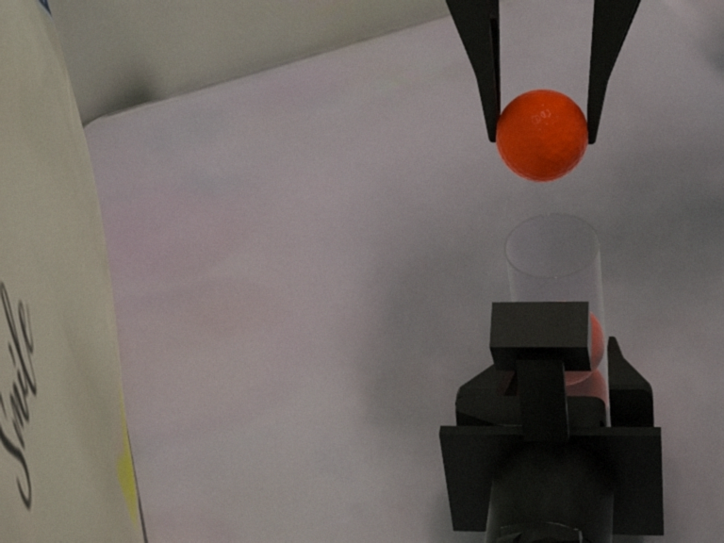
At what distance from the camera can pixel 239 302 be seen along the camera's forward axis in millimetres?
907

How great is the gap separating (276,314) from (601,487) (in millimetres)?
293

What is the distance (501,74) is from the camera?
103.4 cm

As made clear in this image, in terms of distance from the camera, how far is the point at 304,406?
0.834m

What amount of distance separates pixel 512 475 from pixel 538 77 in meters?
0.432

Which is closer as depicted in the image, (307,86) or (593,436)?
(593,436)

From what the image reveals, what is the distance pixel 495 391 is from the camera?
697 mm

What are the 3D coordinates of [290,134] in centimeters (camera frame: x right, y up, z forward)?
(-5.0, 9.7, 102.4)

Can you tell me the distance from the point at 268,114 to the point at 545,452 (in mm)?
454

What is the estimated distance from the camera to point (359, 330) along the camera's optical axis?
871mm

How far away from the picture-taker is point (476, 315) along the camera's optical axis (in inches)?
34.00

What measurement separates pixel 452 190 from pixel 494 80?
0.282 metres

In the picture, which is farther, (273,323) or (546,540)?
(273,323)

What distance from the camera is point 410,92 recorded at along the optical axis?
1036 millimetres

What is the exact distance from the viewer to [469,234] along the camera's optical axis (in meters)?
0.917

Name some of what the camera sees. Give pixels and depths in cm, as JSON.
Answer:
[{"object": "orange golf ball", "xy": [551, 136], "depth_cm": 65.7}]

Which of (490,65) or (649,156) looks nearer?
(490,65)

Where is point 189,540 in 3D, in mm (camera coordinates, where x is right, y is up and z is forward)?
(-92, -144, 777)
